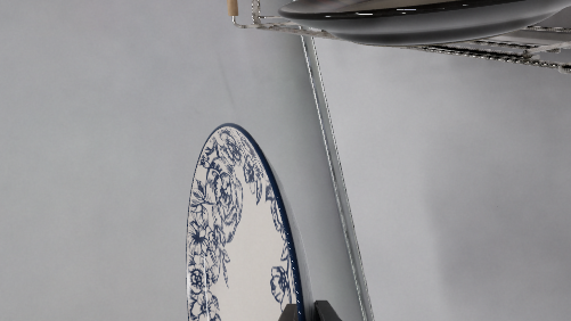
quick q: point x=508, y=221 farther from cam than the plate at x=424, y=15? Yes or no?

yes

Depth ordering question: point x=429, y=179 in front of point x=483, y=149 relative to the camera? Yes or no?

no

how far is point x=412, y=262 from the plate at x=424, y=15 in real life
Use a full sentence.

distance from the plate at x=424, y=15 to point x=412, y=262 is roughly 48.1 cm

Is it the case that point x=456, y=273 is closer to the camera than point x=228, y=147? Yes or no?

no

